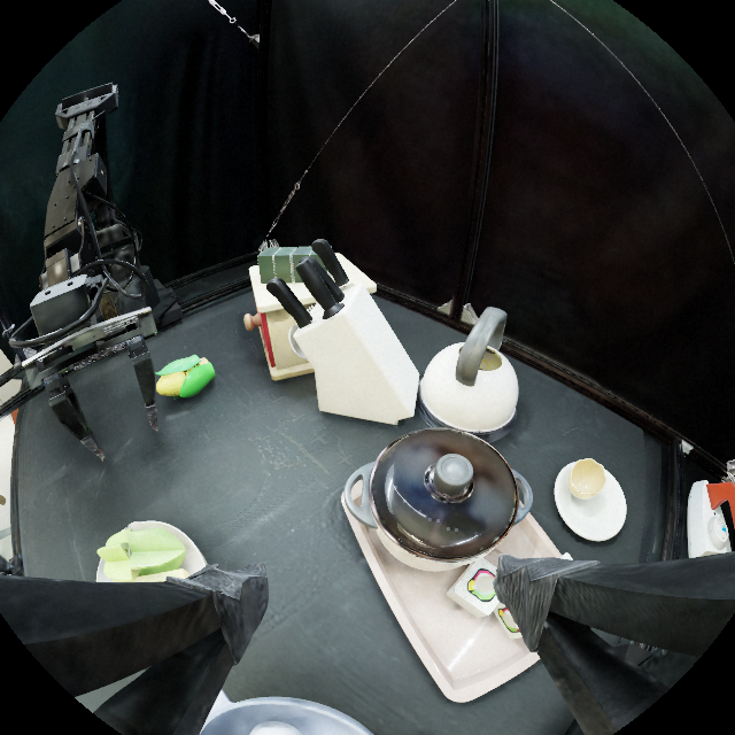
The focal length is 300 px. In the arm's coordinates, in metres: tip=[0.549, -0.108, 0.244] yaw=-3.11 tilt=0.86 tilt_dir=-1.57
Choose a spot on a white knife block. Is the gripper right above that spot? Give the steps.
White knife block: at (374, 373)
Spot straight below the gripper: (367, 619)
Offset right in the image ~ 0.007 m
Offset up in the image ~ 0.207 m
Image right, in the arm's axes = (cos(yaw), sin(yaw)) = (cos(-3.11), sin(-3.11)) = (-1.000, -0.032)
Image up, in the arm's axes = (-sin(yaw), cos(yaw)) = (0.032, -1.000)
Move = offset right * image right + offset up * image up = 0.007 * (-1.000, -0.032) + 0.207 * (0.032, -1.000) = (0.000, -0.207) m
Goal = tip + move = (0.549, -0.108) + (0.000, -0.207) = (0.549, -0.315) m
Length of the move = sqrt(0.000**2 + (-0.207)**2) = 0.207 m
Lined up (within 0.02 m)? 0.207 >= 0.02, so no
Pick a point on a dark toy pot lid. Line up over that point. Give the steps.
Dark toy pot lid: at (471, 497)
Spot straight below the gripper: (367, 619)
Offset right in the image ~ 0.071 m
Offset up in the image ~ 0.074 m
Image right, in the arm's axes = (cos(yaw), sin(yaw)) = (cos(-3.11), sin(-3.11)) = (-1.000, -0.032)
Image up, in the arm's axes = (-sin(yaw), cos(yaw)) = (0.032, -1.000)
Move = offset right * image right + offset up * image up = 0.071 * (-1.000, -0.032) + 0.074 * (0.032, -1.000) = (-0.069, -0.076) m
Goal = tip + move = (0.549, -0.108) + (-0.069, -0.076) = (0.480, -0.184) m
Length of the move = sqrt((-0.069)**2 + (-0.076)**2) = 0.103 m
Already lined up (within 0.02 m)? 0.103 >= 0.02, so no
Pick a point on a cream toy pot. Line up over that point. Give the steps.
Cream toy pot: at (370, 521)
Spot straight below the gripper: (367, 619)
Offset right in the image ~ 0.001 m
Offset up in the image ~ 0.067 m
Image right, in the arm's axes = (cos(yaw), sin(yaw)) = (cos(-3.11), sin(-3.11)) = (-1.000, -0.032)
Image up, in the arm's axes = (-sin(yaw), cos(yaw)) = (0.032, -1.000)
Move = offset right * image right + offset up * image up = 0.001 * (-1.000, -0.032) + 0.067 * (0.032, -1.000) = (0.001, -0.067) m
Goal = tip + move = (0.549, -0.108) + (0.001, -0.067) = (0.550, -0.175) m
Length of the move = sqrt(0.001**2 + (-0.067)**2) = 0.067 m
Already lined up (within 0.02 m)? 0.067 >= 0.02, so no
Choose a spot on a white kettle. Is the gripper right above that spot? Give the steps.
White kettle: at (486, 397)
Spot straight below the gripper: (367, 619)
Offset right in the image ~ 0.123 m
Offset up in the image ~ 0.195 m
Image right, in the arm's axes = (cos(yaw), sin(yaw)) = (cos(-3.11), sin(-3.11)) = (-1.000, -0.032)
Image up, in the arm's axes = (-sin(yaw), cos(yaw)) = (0.032, -1.000)
Move = offset right * image right + offset up * image up = 0.123 * (-1.000, -0.032) + 0.195 * (0.032, -1.000) = (-0.117, -0.199) m
Goal = tip + move = (0.549, -0.108) + (-0.117, -0.199) = (0.432, -0.307) m
Length of the move = sqrt((-0.117)**2 + (-0.199)**2) = 0.231 m
Lined up (within 0.02 m)? 0.231 >= 0.02, so no
